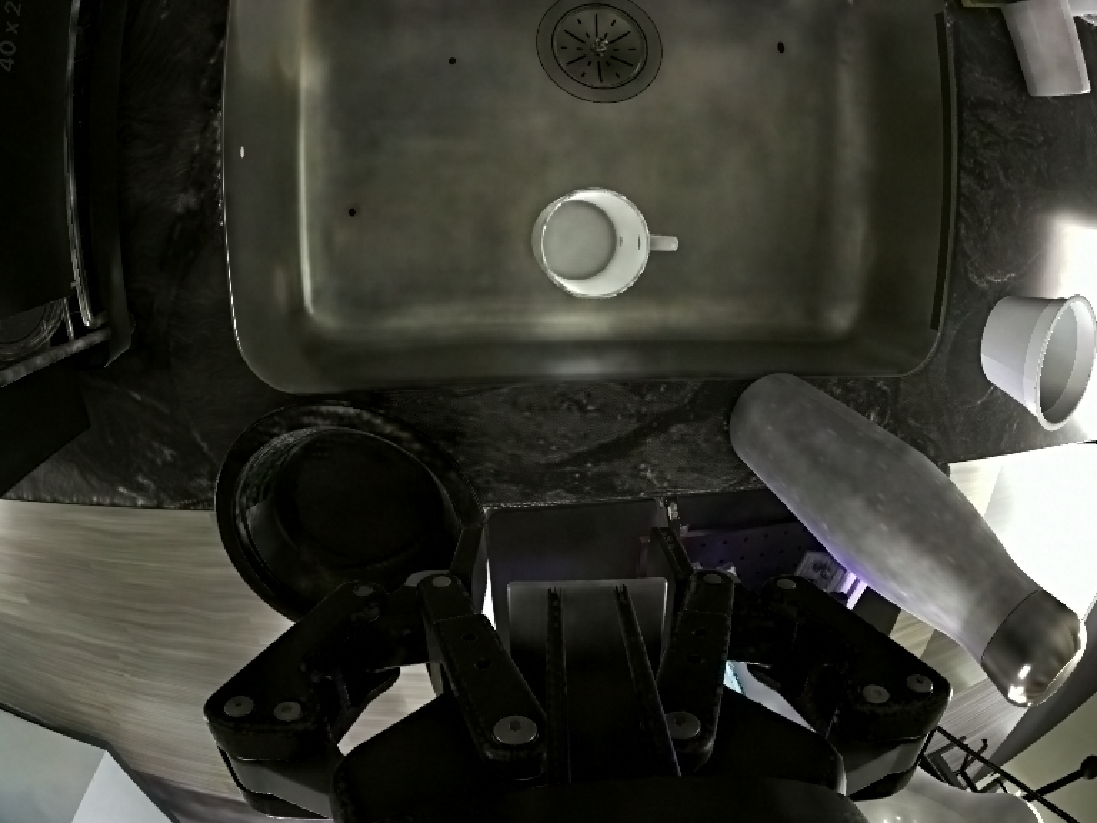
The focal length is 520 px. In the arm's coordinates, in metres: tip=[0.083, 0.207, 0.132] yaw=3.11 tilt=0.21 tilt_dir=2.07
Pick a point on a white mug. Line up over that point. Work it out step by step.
White mug: at (596, 257)
Spot straight below the gripper: (531, 396)
Offset right in the picture ≈ 0.067 m
Offset up in the picture ≈ 0.076 m
Picture right, in the arm's axes = (cos(yaw), sin(yaw)) = (cos(3.11), sin(3.11)) = (-1.000, 0.032)
Picture up, in the arm's axes = (-sin(yaw), cos(yaw)) = (-0.032, -1.000)
Move = offset right × picture right + offset up × picture up = 0.067 × (-1.000, 0.032) + 0.076 × (-0.032, -1.000) = (-0.069, -0.074) m
New position = tip + move = (0.083, 0.207) + (-0.069, -0.074) = (0.014, 0.133) m
Length of the move = √((-0.069)² + (-0.074)²) = 0.101 m
Already lined up (within 0.02 m)? 0.101 ≥ 0.02, so no
